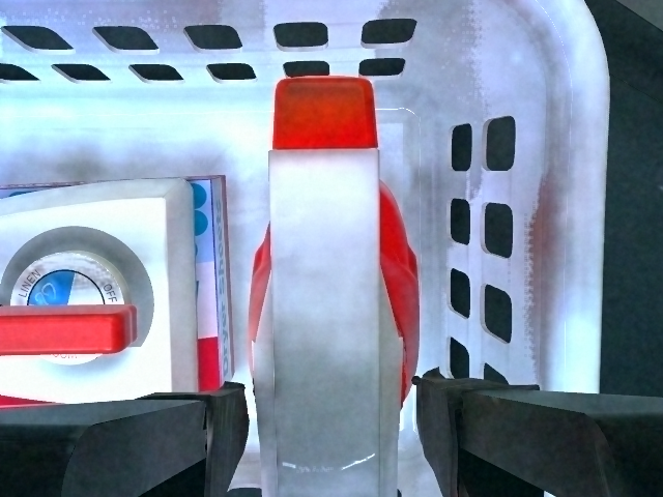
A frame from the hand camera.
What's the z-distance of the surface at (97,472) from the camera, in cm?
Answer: 7.2
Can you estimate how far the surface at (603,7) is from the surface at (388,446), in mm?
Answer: 219
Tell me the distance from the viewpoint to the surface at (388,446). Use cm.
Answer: 12.8
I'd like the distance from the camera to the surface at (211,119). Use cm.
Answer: 27.8
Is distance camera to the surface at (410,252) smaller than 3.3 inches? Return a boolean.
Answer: false
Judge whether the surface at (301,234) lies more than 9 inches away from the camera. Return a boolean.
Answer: false
